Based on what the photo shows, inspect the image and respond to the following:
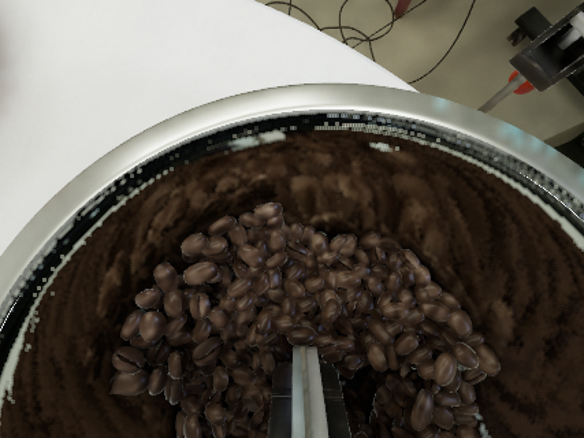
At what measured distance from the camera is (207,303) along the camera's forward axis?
4.05 inches

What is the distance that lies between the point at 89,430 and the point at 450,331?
0.14m

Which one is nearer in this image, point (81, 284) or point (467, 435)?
point (81, 284)

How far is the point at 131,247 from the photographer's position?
3.43 inches

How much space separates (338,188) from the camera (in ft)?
0.34

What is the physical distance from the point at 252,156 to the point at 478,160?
63 mm

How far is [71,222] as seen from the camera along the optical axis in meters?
0.07

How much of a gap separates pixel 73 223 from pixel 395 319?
0.12 m

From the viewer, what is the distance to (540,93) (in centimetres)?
91.4

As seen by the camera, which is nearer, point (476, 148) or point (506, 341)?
point (476, 148)

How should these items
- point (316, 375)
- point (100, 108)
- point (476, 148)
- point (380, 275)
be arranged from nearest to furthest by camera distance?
point (476, 148) < point (316, 375) < point (380, 275) < point (100, 108)

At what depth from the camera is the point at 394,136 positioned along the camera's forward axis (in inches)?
2.93

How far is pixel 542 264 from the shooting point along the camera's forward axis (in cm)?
8.2

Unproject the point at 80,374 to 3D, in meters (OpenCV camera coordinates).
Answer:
(-0.070, 0.051, 0.088)

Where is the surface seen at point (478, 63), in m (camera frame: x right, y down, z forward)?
(0.653, -0.544, 0.933)

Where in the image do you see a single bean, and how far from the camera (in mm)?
(461,356), 106 mm

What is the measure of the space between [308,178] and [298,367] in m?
0.07

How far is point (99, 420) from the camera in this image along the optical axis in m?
0.09
